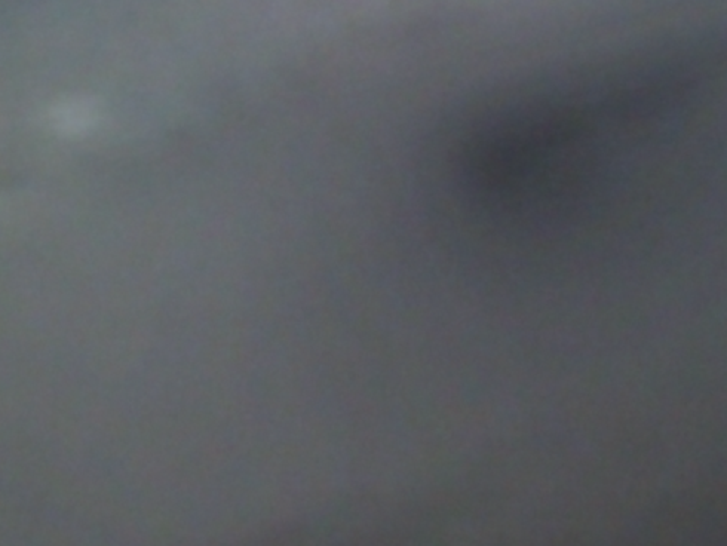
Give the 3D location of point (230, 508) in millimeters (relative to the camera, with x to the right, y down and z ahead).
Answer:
(-12, 21, 127)

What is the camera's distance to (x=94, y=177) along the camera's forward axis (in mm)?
138

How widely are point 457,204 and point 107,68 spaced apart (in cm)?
3.8

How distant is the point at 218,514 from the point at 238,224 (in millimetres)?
29

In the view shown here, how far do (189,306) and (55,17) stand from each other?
0.04 m

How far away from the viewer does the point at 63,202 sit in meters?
0.14

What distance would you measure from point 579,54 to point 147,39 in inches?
1.75

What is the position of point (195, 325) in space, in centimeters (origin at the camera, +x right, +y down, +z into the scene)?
(-1.6, 0.5, 13.3)

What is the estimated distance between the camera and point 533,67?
146mm

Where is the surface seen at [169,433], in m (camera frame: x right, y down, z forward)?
(-0.018, 0.015, 0.129)

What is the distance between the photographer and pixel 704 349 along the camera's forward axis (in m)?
0.14

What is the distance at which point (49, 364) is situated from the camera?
0.429 feet

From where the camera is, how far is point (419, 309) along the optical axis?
135mm

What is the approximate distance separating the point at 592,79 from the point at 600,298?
0.02 meters

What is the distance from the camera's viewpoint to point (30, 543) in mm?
125

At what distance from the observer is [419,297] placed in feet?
0.45

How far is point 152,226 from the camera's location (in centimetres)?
13.7
